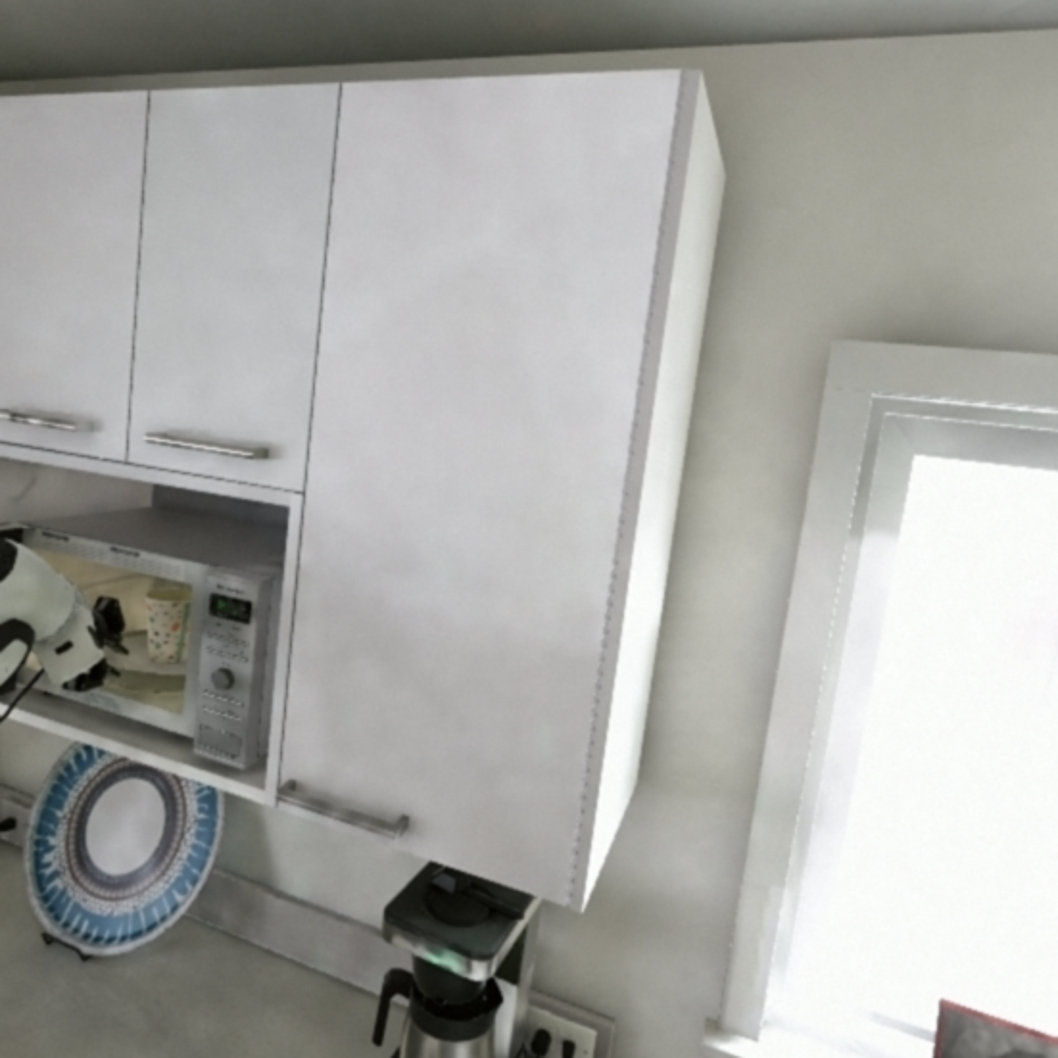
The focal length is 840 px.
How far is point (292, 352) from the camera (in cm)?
103.8
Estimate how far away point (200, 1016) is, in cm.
138.4
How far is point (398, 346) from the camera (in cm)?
98.2
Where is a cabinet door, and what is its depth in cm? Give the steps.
Position in the image: (480, 242)
Edge pixels: (405, 852), (512, 74)
Span in the image = √((512 − 405)² + (852 − 74)²) = 785 px
Actual span ≈ 91.2 cm
Distance = focal length × actual span / span in the image = 840 × 91.2 / 785 = 97.6 cm
